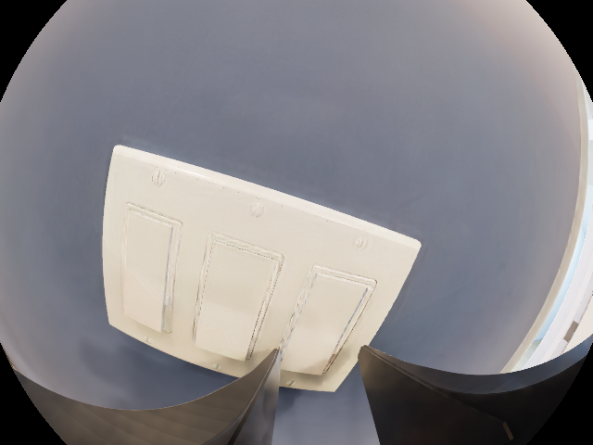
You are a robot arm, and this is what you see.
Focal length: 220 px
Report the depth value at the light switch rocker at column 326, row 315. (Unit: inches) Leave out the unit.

4

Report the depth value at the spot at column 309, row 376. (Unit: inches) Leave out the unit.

4

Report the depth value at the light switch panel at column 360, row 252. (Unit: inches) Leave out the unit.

4

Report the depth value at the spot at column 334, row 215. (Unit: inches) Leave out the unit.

4

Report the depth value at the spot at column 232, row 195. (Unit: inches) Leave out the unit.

3

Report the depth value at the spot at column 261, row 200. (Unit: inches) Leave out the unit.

3

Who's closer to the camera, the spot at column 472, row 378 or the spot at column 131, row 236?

spot at column 472, row 378

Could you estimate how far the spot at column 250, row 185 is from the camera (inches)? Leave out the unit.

3

